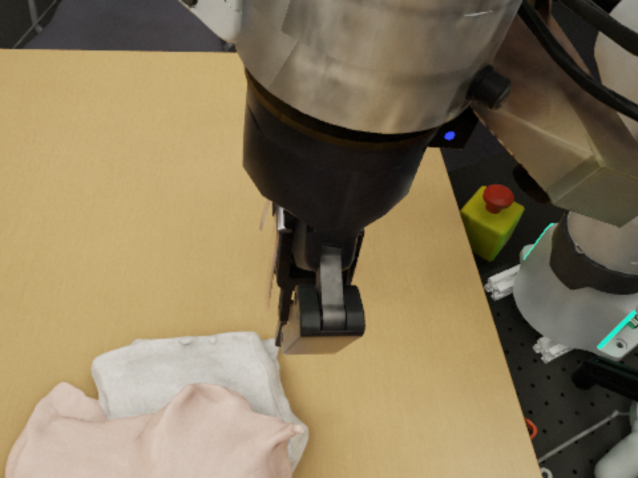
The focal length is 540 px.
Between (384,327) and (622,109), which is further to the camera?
(384,327)

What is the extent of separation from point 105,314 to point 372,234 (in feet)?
1.126

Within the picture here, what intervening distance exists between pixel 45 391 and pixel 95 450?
0.419 feet

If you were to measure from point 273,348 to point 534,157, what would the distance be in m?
0.455

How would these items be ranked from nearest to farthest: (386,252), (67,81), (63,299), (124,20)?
(63,299) < (386,252) < (67,81) < (124,20)

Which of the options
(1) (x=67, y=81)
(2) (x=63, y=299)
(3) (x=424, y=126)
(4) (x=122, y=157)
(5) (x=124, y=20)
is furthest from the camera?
(5) (x=124, y=20)

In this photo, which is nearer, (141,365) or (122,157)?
(141,365)

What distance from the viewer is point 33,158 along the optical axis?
764 mm

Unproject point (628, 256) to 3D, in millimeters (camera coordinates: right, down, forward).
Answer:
(319, 19, 558)

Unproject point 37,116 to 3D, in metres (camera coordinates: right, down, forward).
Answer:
(-0.429, -0.187, 0.822)

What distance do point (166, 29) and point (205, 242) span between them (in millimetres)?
917

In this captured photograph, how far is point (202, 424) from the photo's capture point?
1.443 ft

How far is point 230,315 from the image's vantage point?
625 mm

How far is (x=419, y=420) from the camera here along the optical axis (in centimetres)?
56.1

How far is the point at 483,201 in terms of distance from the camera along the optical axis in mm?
791

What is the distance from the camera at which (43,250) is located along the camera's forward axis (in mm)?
666

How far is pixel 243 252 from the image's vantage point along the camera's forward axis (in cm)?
68.3

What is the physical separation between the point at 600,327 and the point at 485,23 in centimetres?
59.7

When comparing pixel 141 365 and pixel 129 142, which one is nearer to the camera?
pixel 141 365

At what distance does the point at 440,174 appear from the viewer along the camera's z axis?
79.7cm

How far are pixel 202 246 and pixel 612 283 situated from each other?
0.478m

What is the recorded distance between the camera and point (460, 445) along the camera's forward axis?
1.795 ft

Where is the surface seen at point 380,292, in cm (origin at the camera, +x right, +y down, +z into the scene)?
(7.5, 6.6, 65.8)
